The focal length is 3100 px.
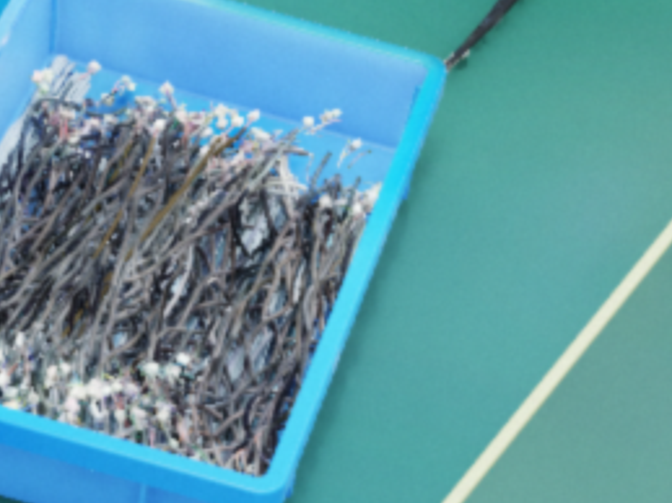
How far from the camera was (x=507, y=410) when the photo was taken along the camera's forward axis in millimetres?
1930

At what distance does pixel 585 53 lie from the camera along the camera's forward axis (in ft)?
7.297

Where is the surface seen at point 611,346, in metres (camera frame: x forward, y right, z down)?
(1.988, 0.177, 0.061)

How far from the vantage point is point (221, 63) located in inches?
82.59

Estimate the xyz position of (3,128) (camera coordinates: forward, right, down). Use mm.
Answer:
(2054, -218, -81)

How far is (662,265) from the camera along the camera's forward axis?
2056 millimetres

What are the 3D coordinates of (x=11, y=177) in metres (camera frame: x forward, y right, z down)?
(1.978, -0.205, -0.047)

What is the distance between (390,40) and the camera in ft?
7.226

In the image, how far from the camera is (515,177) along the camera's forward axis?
2.105m

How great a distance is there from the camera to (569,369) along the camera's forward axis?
77.31 inches

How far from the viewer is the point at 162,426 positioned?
5.949 ft

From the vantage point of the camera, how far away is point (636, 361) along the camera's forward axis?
1.980 metres
